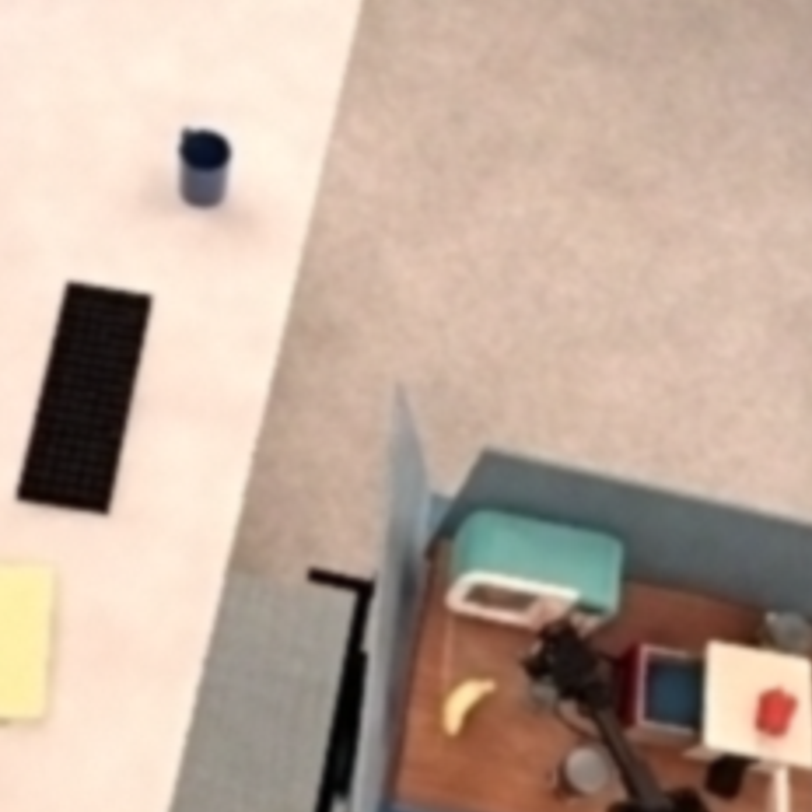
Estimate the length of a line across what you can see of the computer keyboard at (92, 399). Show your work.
Real size ≈ 12.7 cm
Endpoints: (42, 389), (128, 407)
Size in pixels = √((128 − 42)² + (407 − 389)²) = 88 px
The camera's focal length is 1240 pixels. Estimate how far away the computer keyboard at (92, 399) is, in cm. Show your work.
Distance = focal length × real size ÷ size in pixels = 1240 × 12.7 ÷ 88 = 179.0 cm
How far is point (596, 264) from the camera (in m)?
2.856
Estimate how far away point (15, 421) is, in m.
1.778
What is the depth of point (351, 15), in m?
2.128
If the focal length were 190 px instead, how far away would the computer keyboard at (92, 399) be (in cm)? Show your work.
Distance = focal length × real size ÷ size in pixels = 190 × 12.7 ÷ 88 = 27.4 cm
